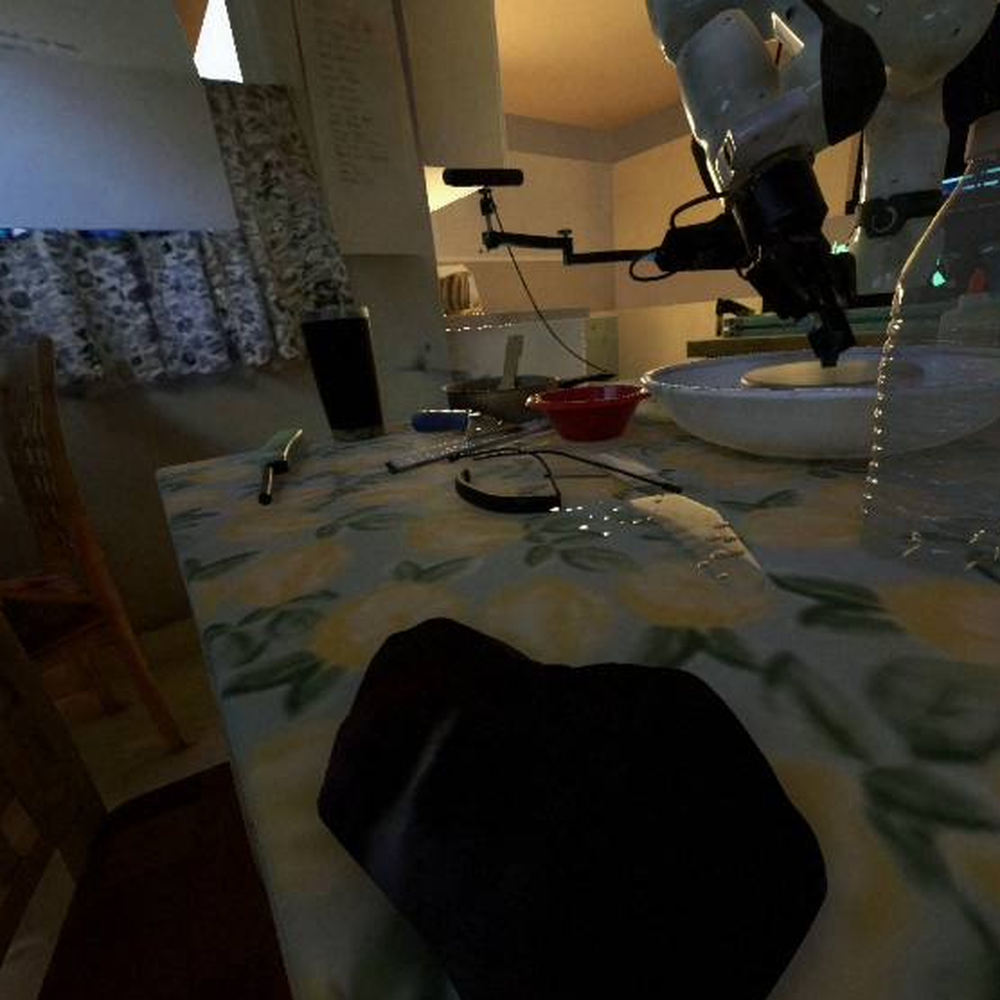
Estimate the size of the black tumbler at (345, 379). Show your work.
Actual span ≈ 17.0 cm
Opposite edges: (331, 307), (358, 442)
Span in the image = √((358 - 331)² + (442 - 307)²) = 138 px
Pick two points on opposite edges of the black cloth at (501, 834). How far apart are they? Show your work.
Actual span ≈ 12.3 cm
Opposite edges: (320, 794), (821, 906)
Span in the image = √((821 - 320)² + (906 - 794)²) = 513 px
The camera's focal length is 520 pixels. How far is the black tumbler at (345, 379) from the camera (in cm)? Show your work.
Depth = focal length × actual span / span in the image = 520 × 17.0 / 138 = 64.1 cm
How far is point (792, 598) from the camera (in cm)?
24.9
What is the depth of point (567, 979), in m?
0.098
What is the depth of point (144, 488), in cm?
148.0
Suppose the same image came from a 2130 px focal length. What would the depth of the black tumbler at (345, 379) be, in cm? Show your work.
Depth = focal length × actual span / span in the image = 2130 × 17.0 / 138 = 262.4 cm
